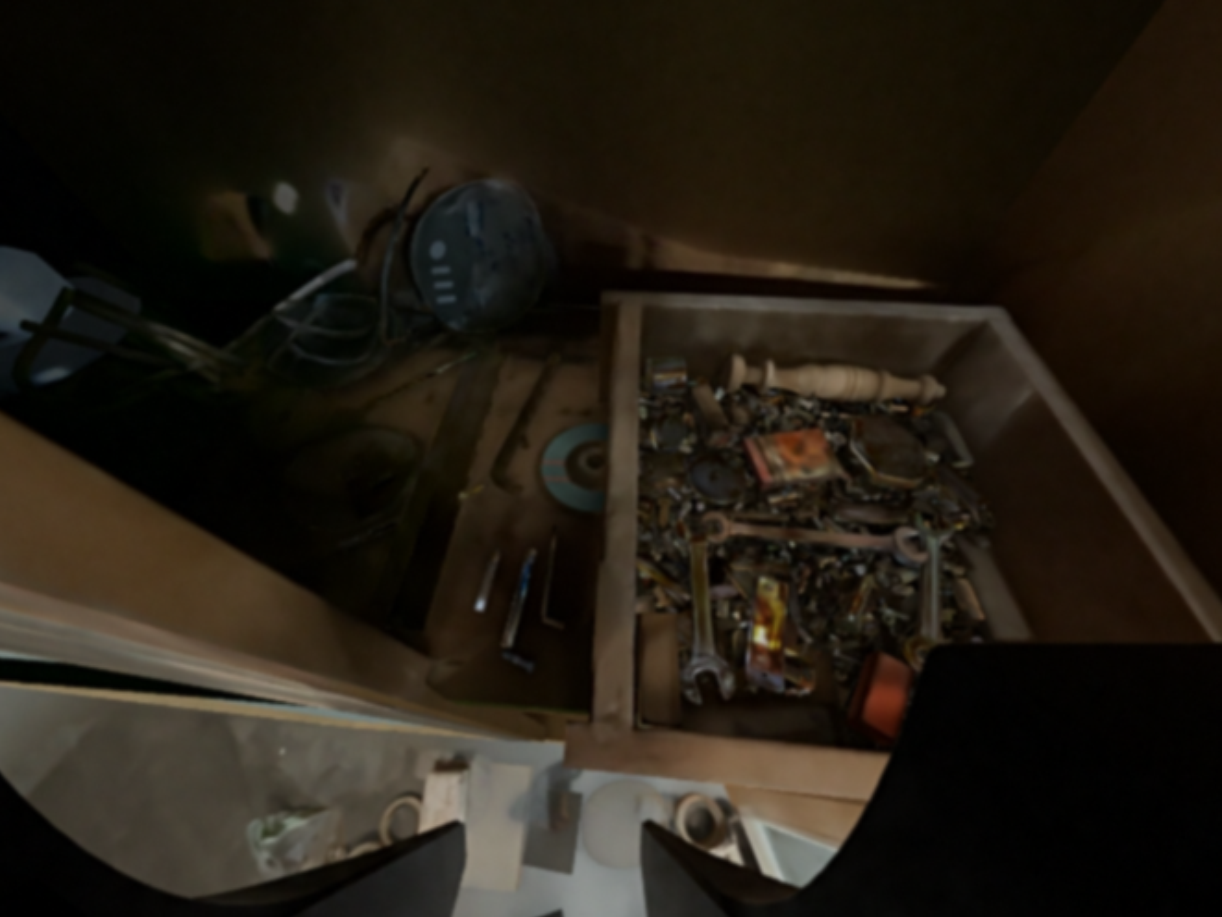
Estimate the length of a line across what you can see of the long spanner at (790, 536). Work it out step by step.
Actual span: about 12.6 cm
Edge pixels: (719, 530), (905, 546)
Apparent span = sqrt((905 - 719)^2 + (546 - 530)^2) = 187 px
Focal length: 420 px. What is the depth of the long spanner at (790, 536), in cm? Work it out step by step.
Depth = focal length * actual span / apparent span = 420 * 12.6 / 187 = 28.3 cm
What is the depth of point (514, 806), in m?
1.102
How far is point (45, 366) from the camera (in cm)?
32.5
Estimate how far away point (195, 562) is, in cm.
12.7
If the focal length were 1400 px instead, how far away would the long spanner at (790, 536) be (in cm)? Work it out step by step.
Depth = focal length * actual span / apparent span = 1400 * 12.6 / 187 = 94.3 cm
